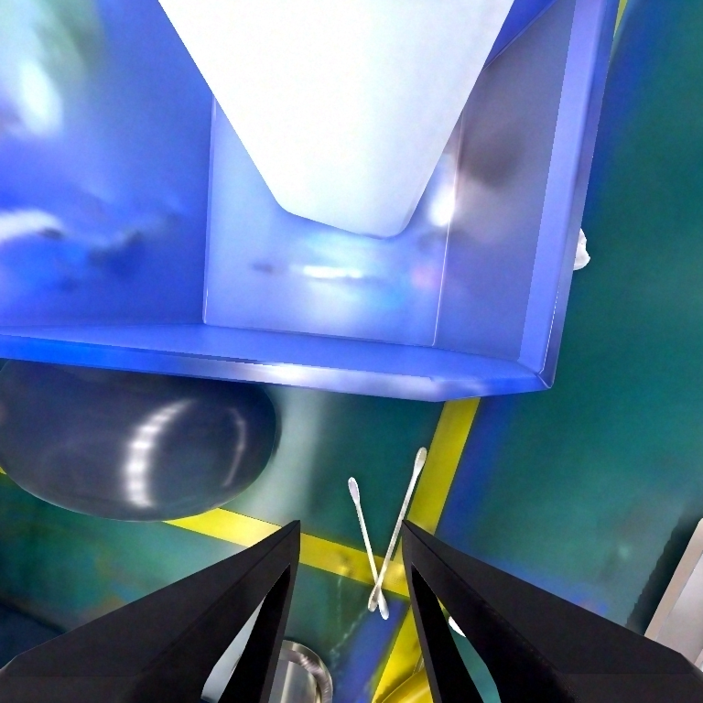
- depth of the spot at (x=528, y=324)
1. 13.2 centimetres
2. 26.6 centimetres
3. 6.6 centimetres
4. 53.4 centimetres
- 3.
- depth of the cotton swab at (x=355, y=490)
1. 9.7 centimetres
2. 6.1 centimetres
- 1.
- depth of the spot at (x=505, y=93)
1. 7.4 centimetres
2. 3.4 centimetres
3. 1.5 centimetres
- 1.
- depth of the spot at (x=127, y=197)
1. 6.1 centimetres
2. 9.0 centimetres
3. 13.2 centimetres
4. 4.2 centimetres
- 1.
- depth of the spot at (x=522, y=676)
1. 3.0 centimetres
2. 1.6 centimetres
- 1.
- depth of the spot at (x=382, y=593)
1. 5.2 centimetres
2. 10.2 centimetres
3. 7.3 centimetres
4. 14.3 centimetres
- 2.
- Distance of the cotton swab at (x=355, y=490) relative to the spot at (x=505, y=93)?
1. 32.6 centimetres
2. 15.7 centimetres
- 2.
